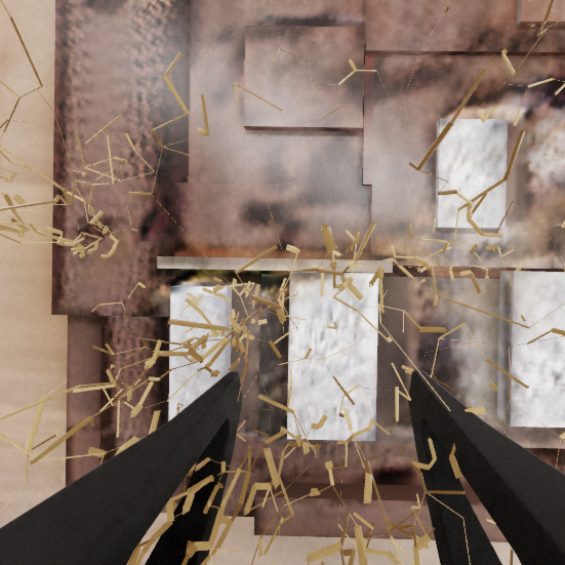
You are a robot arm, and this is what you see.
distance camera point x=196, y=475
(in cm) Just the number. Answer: 9.7
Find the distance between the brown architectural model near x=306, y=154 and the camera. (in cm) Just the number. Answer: 16.1
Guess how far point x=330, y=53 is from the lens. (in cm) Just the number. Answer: 15.2
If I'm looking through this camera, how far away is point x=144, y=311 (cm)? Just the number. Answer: 18.3
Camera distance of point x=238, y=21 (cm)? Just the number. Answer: 16.3
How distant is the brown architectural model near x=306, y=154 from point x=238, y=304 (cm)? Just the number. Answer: 8.5
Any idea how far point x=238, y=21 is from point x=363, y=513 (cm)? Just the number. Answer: 25.6
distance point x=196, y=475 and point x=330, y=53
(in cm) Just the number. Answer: 18.3
